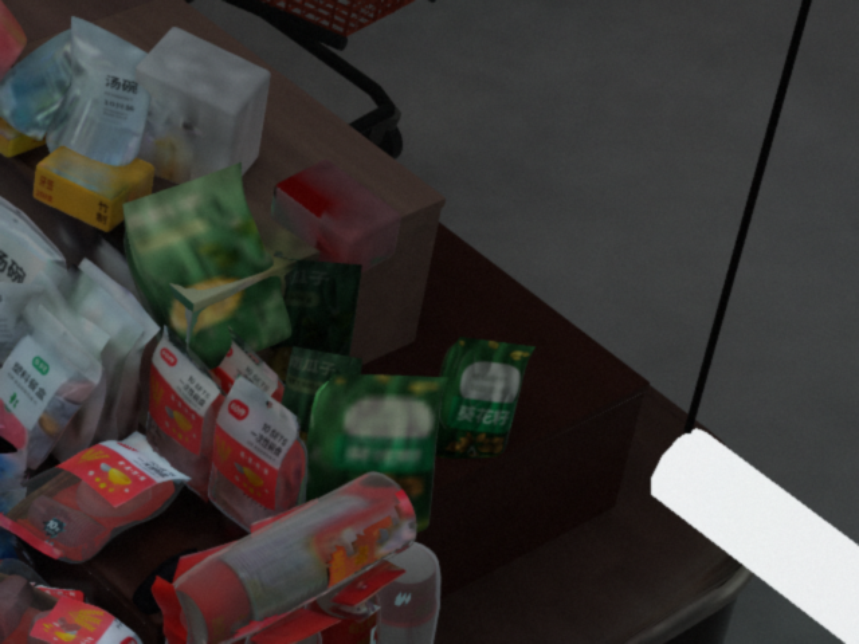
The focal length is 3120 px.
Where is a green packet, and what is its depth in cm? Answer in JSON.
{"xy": [191, 236], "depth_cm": 460.6}
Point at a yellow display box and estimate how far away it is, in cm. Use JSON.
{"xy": [74, 177], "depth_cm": 464.5}
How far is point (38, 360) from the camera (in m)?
4.597
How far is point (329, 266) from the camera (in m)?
4.684
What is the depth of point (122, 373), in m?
4.599
